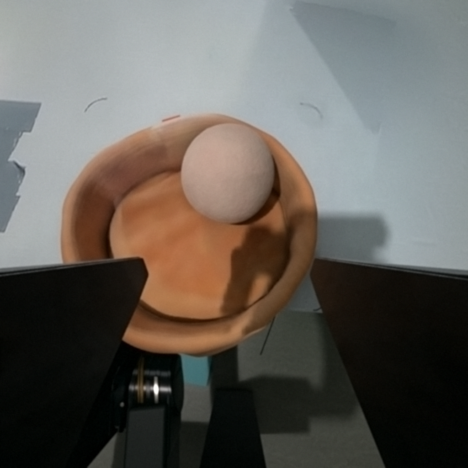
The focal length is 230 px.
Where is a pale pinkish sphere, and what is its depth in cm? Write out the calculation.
Position in the image: (243, 162)
Edge pixels: (227, 123), (227, 223)
Size in pixels = 223 - 123 = 100 px
Physical size ≈ 8.1 cm
Depth = focal length * physical size / size in pixels = 230 * 8.1 / 100 = 18.6 cm
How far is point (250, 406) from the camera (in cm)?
75.8
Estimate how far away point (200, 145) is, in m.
0.18
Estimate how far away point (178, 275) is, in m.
0.23
